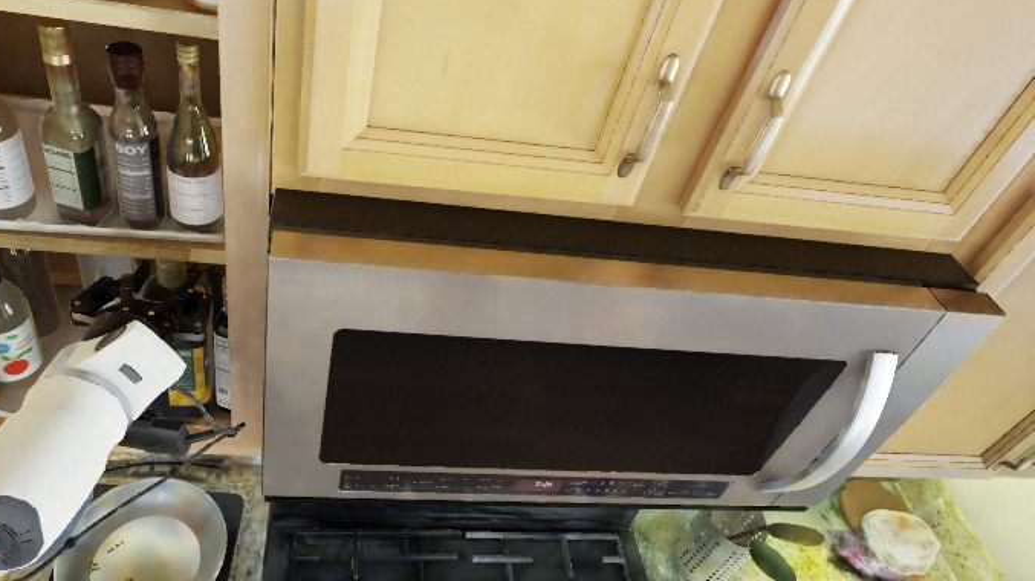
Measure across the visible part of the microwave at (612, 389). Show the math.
True span ≈ 65.6 cm
Endpoints: (264, 359), (880, 413)
Span in the image = sqrt((880 - 264)^2 + (413 - 359)^2) = 618 px
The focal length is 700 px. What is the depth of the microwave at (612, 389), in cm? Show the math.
Distance = focal length * true span / span in the image = 700 * 65.6 / 618 = 74.3 cm
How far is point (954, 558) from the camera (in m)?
1.566
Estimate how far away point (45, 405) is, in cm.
56.9
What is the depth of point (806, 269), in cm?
72.3
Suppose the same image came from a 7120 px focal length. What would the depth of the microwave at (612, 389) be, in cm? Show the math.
Distance = focal length * true span / span in the image = 7120 * 65.6 / 618 = 755.8 cm
